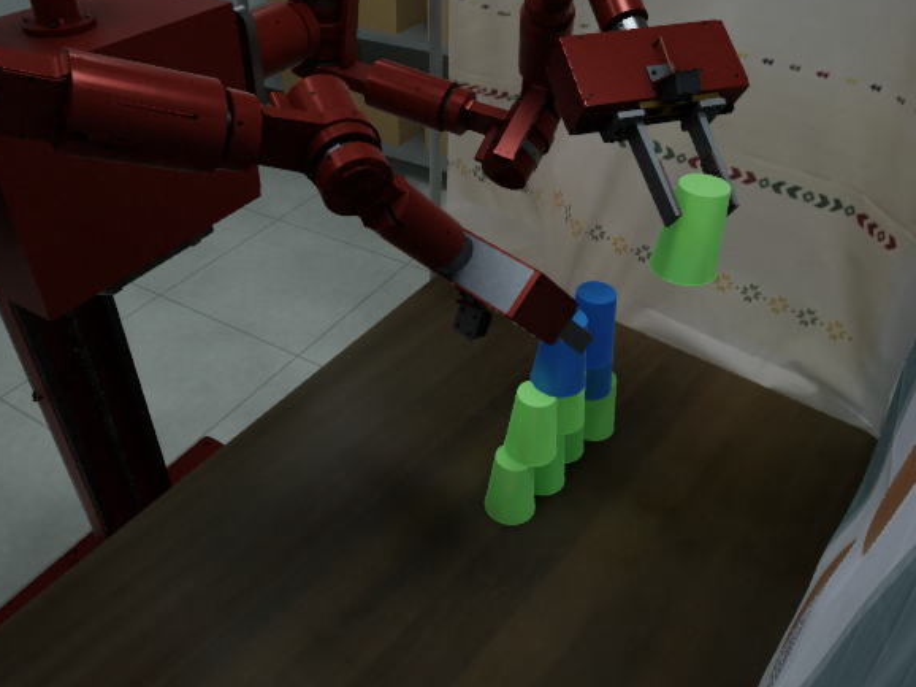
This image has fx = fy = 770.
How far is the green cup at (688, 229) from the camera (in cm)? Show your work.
Physical span ≈ 9.7 cm
Edges: (679, 285), (699, 173)
Span in the image = sqrt((699 - 679)^2 + (285 - 173)^2) = 114 px
Depth = focal length * physical span / span in the image = 770 * 9.7 / 114 = 65.5 cm
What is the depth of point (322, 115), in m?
0.52
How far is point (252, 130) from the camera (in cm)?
47.8
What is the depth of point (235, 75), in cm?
83.6
